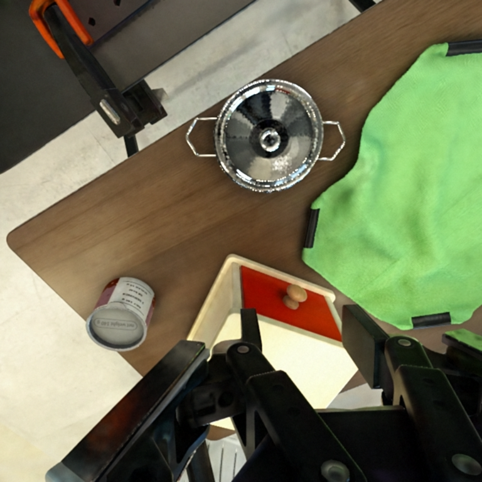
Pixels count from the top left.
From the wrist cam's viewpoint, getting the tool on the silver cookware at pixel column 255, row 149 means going up.
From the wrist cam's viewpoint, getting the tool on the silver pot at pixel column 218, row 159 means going up.
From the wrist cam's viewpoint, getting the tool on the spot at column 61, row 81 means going up.
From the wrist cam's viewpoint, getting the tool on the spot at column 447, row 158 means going up.
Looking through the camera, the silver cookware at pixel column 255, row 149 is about 30.8 cm away.
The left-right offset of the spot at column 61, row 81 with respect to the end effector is 17.5 cm left.
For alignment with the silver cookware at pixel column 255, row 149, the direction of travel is left.
